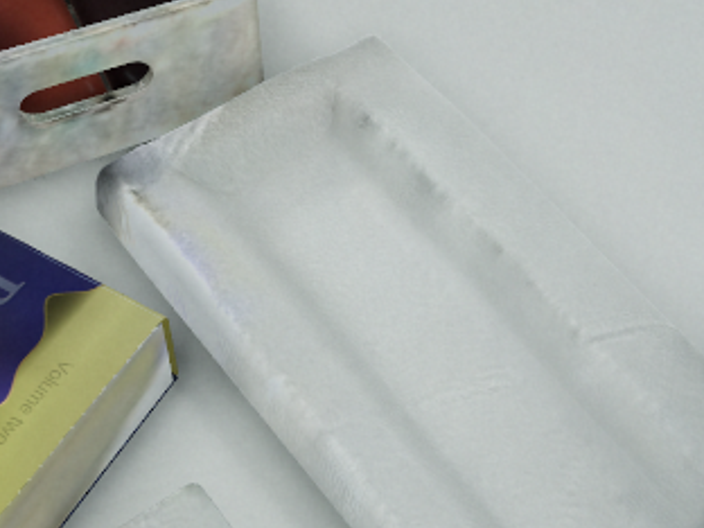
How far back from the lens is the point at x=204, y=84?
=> Roughly 501 millimetres
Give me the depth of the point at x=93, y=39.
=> Roughly 461 millimetres
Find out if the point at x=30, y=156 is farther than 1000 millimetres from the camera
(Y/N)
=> N
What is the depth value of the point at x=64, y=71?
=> Roughly 467 millimetres
